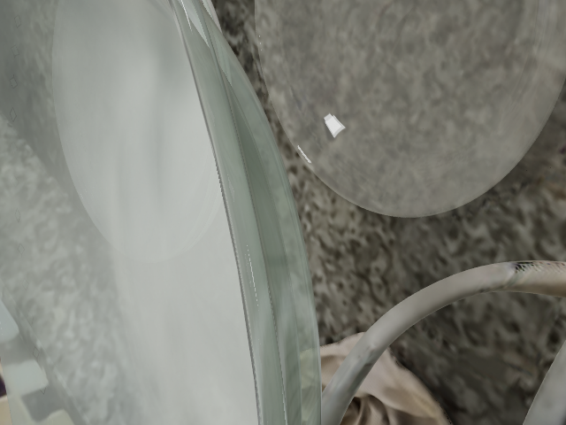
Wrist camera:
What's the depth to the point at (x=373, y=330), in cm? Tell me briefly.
Seen from the camera, the point at (x=373, y=330) lies at a depth of 20 cm.
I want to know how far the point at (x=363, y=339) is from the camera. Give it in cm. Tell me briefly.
The point at (x=363, y=339) appears at a camera distance of 20 cm.
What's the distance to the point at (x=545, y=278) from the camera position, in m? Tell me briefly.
Seen from the camera, the point at (x=545, y=278) lies at a depth of 0.22 m.
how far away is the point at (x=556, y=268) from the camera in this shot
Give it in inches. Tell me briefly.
Relative to the camera, the point at (x=556, y=268) sits at a depth of 9 in.
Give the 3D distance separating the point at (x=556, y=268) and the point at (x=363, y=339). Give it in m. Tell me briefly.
From the point at (x=556, y=268) to the point at (x=363, y=339) it is 0.06 m.
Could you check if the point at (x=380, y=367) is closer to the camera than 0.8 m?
Yep.
